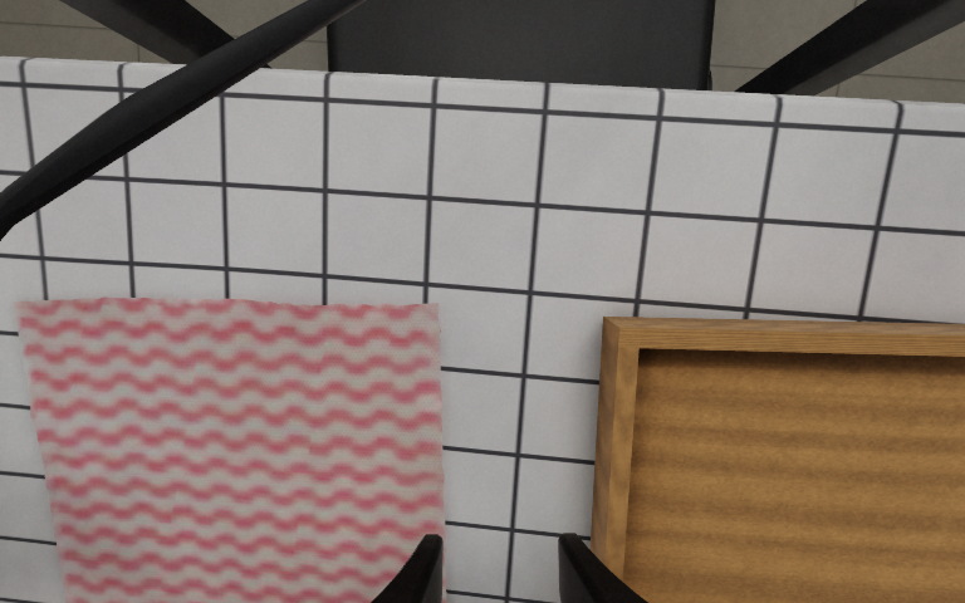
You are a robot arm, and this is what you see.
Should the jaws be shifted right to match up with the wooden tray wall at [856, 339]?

Yes.

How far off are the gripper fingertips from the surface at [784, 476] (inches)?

5.4 inches.

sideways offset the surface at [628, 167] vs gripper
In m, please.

0.057 metres right.

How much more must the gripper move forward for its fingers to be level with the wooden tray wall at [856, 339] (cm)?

1.6 centimetres.

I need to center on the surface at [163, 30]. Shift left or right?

Left.

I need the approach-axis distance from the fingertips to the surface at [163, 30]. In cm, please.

17.6 centimetres.

